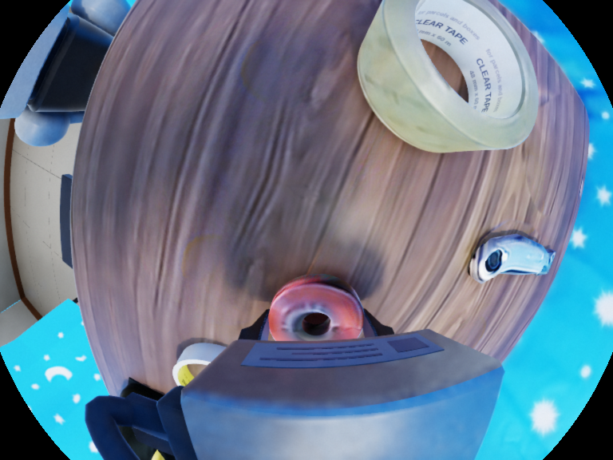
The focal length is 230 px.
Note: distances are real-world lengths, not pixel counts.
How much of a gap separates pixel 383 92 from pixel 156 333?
0.940 feet

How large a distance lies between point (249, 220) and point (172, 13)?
207mm

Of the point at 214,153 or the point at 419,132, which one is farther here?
the point at 214,153

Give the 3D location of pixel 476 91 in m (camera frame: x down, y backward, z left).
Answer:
(-0.109, -0.120, -0.134)

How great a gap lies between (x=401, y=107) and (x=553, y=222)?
0.262 meters

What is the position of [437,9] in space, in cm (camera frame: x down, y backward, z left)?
(-14.1, -7.8, -8.4)

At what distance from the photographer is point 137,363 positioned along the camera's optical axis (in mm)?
203

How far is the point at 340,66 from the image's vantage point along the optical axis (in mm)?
130

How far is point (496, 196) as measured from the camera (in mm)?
152

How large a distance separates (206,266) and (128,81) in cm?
18.1

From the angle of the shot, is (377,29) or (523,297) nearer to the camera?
(377,29)

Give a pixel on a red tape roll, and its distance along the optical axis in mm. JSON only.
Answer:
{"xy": [298, 304], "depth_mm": 145}

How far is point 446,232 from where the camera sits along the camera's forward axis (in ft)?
0.525

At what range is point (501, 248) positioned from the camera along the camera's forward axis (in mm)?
148

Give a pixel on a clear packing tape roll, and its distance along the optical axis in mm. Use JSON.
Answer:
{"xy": [398, 55], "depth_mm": 73}

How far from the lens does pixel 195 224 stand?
6.20 inches

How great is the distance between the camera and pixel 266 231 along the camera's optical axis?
0.159 meters

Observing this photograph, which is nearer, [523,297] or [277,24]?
[277,24]

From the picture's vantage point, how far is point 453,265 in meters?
0.168
